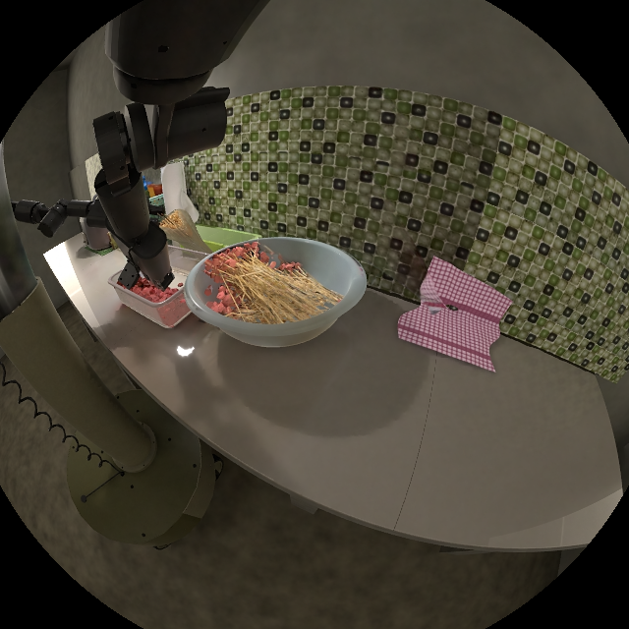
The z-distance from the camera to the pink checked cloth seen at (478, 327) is 20.2 inches.
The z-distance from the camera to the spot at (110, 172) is 4.3 inches.
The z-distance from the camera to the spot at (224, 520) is 27.5 inches.
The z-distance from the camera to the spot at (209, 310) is 14.2 inches.
